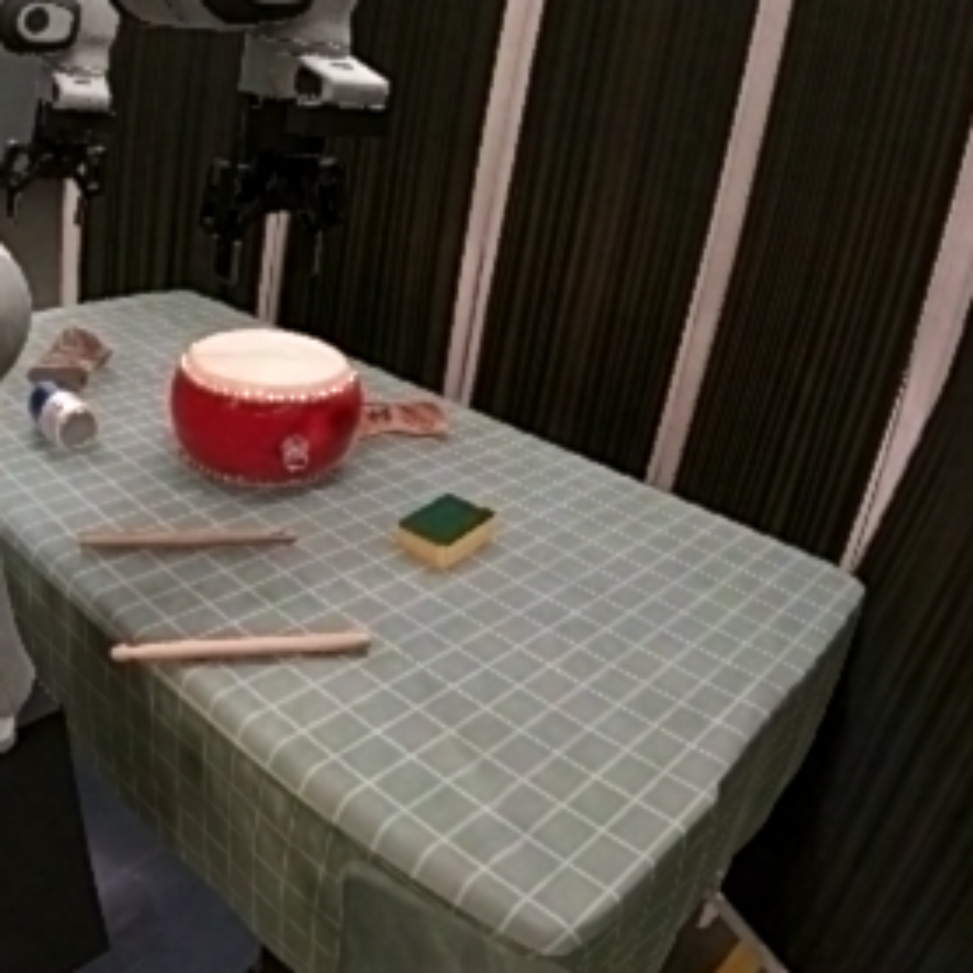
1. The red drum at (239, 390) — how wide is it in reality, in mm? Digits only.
235
